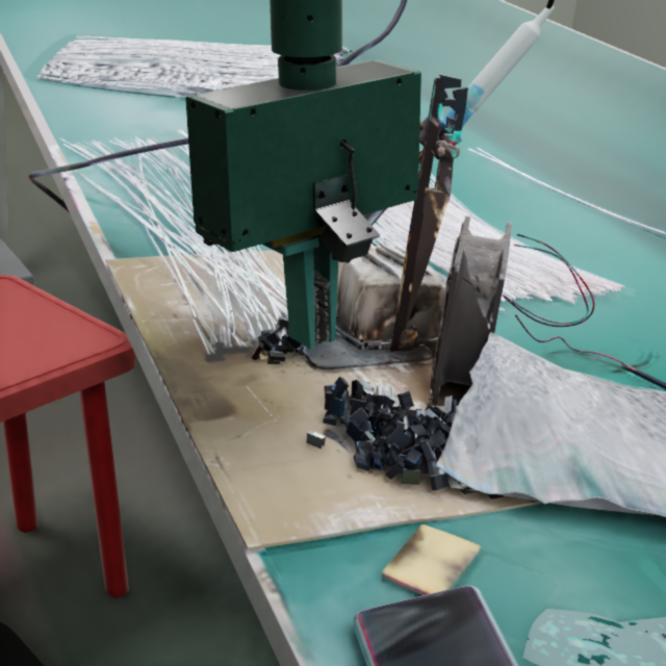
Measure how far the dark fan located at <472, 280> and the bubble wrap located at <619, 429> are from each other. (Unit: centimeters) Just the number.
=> 16.2
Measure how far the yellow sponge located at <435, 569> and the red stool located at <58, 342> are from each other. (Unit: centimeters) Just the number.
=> 103.0
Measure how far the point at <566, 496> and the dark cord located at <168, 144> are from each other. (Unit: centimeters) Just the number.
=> 68.3
